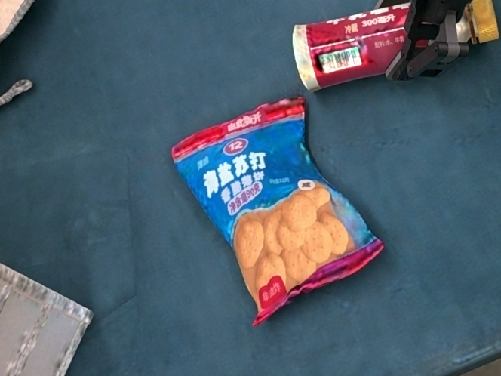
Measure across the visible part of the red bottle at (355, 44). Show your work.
Actual size ~ 5.1 cm
Opposite edges: (350, 15), (362, 77)
Apparent size = sqrt((362 - 350)**2 + (77 - 15)**2) = 63 px
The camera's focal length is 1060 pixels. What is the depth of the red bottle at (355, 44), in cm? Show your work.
Distance from the camera = focal length * actual size / apparent size = 1060 * 5.1 / 63 = 85.8 cm
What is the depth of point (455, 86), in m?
0.887
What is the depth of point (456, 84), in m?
0.887
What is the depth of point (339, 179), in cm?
87.8
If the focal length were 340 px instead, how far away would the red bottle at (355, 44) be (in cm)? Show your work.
Distance from the camera = focal length * actual size / apparent size = 340 * 5.1 / 63 = 27.5 cm
